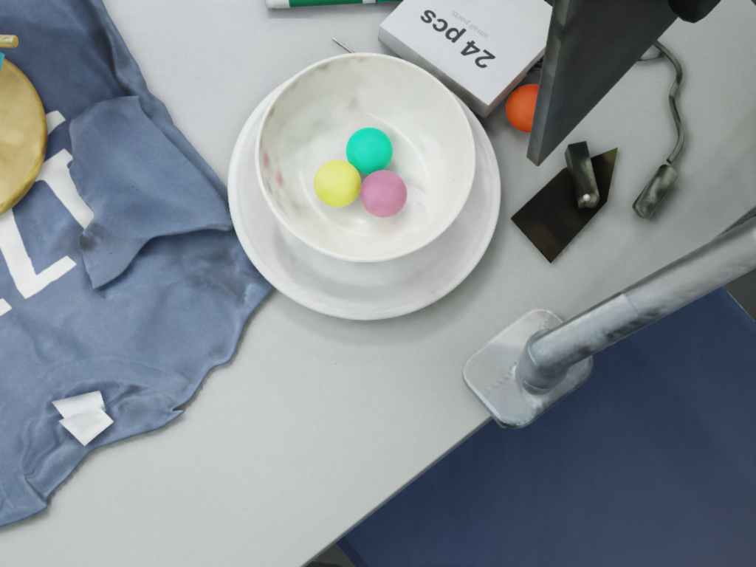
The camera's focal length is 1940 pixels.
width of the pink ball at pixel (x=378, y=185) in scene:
4 cm
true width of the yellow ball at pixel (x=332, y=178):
4 cm
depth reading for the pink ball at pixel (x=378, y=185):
159 cm
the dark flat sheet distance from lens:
164 cm
